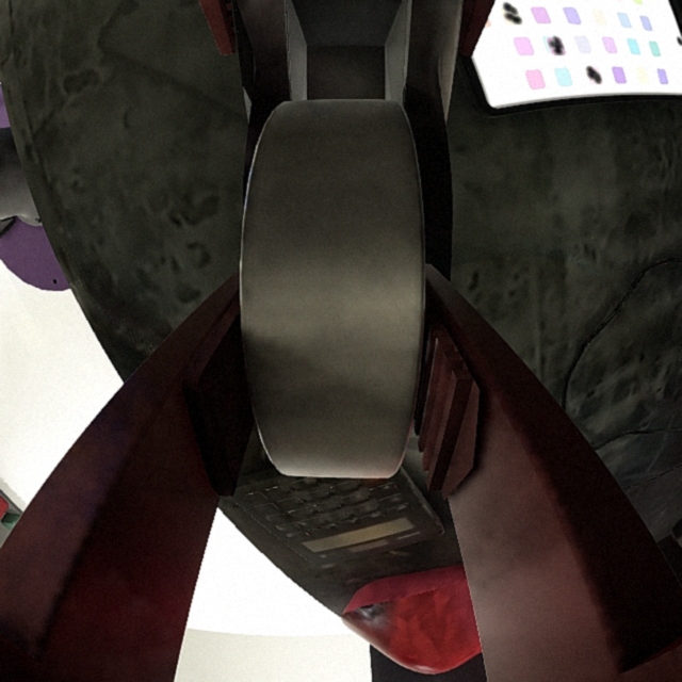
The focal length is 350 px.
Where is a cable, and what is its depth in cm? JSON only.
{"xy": [571, 369], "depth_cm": 19.0}
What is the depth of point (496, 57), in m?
0.105
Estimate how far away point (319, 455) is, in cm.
6.1
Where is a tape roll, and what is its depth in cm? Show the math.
Location: (315, 199)
Opposite edges: (240, 288), (425, 288)
Apparent span = 425 - 240 = 185 px
Physical span ≈ 2.5 cm
Depth = focal length * physical span / apparent span = 350 * 2.5 / 185 = 4.7 cm
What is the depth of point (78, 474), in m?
0.021
